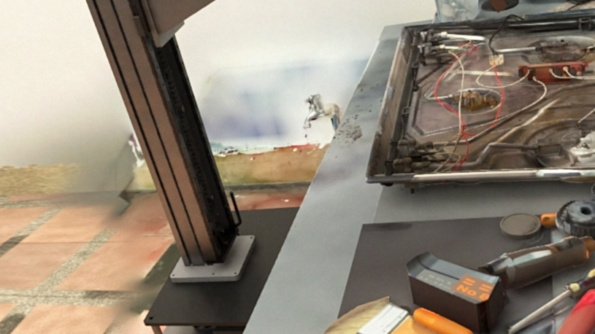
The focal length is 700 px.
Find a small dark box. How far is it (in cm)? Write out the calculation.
Location: (475, 294)
Edge pixels: (408, 276), (502, 310)
Span in pixels = √((502 - 408)² + (310 - 276)²) = 100 px
Actual span ≈ 10.1 cm
Distance = focal length × actual span / span in pixels = 700 × 10.1 / 100 = 70.7 cm
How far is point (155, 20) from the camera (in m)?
1.422
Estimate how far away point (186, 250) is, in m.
1.791
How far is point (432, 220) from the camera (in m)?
0.901
